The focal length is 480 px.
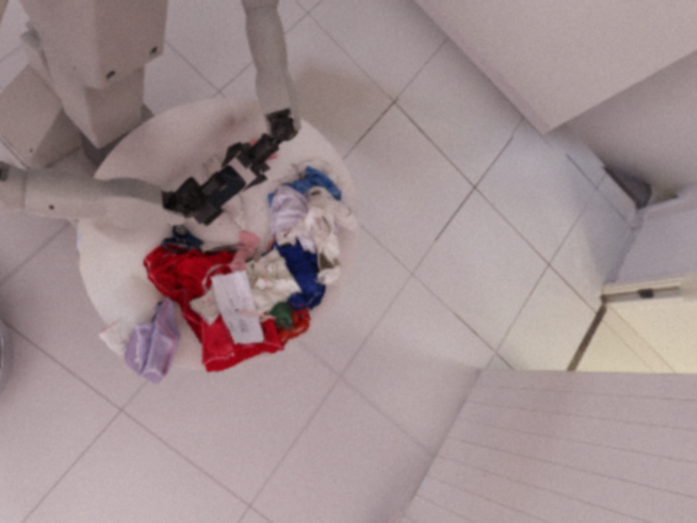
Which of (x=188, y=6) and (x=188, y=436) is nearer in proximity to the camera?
(x=188, y=436)

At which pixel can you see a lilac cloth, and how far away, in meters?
(151,342), 1.260 meters

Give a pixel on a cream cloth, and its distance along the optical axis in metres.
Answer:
(327, 249), 1.493 metres

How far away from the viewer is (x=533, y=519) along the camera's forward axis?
1.715 meters

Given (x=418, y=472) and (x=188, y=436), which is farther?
(x=418, y=472)

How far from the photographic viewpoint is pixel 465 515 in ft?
6.439

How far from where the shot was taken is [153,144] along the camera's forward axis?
144.2cm

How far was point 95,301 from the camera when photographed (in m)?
1.292

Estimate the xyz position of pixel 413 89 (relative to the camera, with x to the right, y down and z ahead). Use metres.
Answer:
(0.368, -0.988, 2.754)

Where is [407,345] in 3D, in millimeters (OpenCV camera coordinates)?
(294, 421, 2419)

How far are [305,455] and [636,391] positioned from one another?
52.27 inches

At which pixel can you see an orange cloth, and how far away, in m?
(299,317), 1.485 m

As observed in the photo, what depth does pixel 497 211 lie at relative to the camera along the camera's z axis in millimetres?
2839

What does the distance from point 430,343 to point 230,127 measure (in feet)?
4.933

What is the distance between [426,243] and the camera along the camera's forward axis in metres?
2.586

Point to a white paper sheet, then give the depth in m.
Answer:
(240,295), 1.401 m

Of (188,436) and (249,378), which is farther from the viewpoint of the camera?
(249,378)

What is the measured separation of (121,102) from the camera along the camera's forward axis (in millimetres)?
1306

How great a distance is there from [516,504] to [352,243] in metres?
1.159

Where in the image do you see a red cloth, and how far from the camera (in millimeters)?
(188, 279), 1382 millimeters

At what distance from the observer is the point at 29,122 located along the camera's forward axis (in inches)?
60.13

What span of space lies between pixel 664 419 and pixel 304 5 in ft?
8.108
